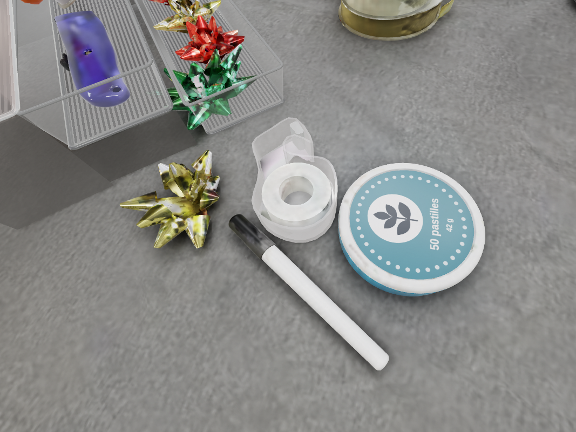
How far is the small clear tape roll near (x=290, y=178) located from the gold bow near (x=196, y=206)? Give it in mm. Digits only. -> 69
How far is point (x=496, y=132) located from point (x=25, y=228)? Give it in mm. Digits only. -> 346
How far is point (x=328, y=363) located from the red bow near (x=223, y=46)? Give it in mm. Digits only. -> 256
How far is point (x=413, y=245) located from point (x=424, y=215)? Give it in mm. Digits only. -> 19
How far is point (x=107, y=251) located from point (x=21, y=264)? Give it in mm. Digits only. -> 59
